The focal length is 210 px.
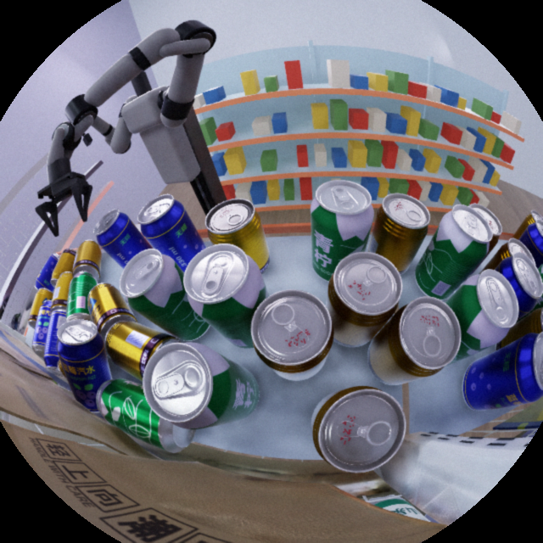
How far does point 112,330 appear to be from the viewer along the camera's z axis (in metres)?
0.204

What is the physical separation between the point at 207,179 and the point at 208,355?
95.2cm

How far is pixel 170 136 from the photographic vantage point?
0.594 meters

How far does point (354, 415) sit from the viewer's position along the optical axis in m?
0.109

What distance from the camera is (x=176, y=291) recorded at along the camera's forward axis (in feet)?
0.602

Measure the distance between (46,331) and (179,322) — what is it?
1.154ft

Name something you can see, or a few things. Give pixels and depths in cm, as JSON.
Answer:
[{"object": "standing gold can", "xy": [281, 340], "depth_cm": 14.7}, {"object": "standing green can", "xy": [461, 232], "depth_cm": 14.5}]

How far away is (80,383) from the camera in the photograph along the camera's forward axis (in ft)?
0.490

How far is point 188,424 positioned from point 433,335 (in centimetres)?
18.2

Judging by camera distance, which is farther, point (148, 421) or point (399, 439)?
point (148, 421)

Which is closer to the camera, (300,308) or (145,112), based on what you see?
(300,308)

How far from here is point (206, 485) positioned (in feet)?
0.261

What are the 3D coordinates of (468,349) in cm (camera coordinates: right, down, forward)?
(17.0, 6.7, 11.9)

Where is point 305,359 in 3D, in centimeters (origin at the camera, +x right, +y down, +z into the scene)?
(2.3, 6.1, 13.9)

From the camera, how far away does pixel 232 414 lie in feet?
0.431

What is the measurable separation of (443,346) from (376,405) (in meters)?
0.070

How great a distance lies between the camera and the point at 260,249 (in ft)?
0.831

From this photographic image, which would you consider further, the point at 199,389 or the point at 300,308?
the point at 300,308
